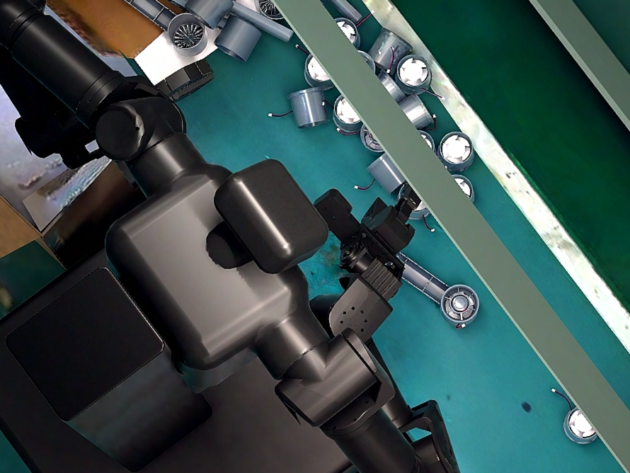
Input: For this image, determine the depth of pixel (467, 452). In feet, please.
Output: Roughly 14.8 feet.
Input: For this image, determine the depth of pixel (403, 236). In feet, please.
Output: Roughly 14.2 feet.
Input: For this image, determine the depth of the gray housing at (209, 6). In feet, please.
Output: Roughly 14.8 feet.
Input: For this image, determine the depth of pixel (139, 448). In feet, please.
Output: Roughly 15.2 feet.
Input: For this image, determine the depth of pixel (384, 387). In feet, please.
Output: Roughly 13.2 feet.
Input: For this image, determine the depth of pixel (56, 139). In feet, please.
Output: Roughly 14.4 feet.
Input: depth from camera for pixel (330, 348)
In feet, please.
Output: Roughly 13.1 feet.
